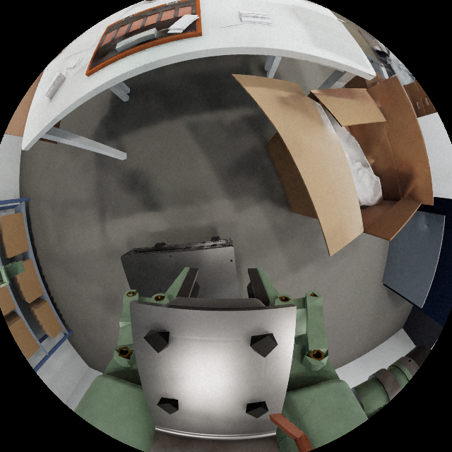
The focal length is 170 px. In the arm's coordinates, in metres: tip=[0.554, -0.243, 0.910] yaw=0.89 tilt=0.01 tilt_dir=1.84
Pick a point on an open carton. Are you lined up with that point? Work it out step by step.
Open carton: pixel (306, 131)
Going straight down, the gripper lands at: (224, 208)
Offset right in the picture ≈ 0.200 m
Offset up in the picture ≈ 0.243 m
Picture right, in the arm's axes = (cos(yaw), sin(yaw)) = (cos(0.89), sin(0.89)) = (0.629, 0.777)
Picture up, in the arm's axes = (-sin(yaw), cos(yaw)) = (-0.777, 0.629)
Move = offset right × picture right + offset up × picture up = 0.200 × (0.629, 0.777) + 0.243 × (-0.777, 0.629) = (-0.063, 0.308) m
New position = tip + move = (0.554, -0.243) + (-0.063, 0.308) = (0.491, 0.065) m
Distance to move = √((-0.063)² + 0.308²) = 0.314 m
Lined up (within 0.02 m)? 0.314 ≥ 0.02, so no
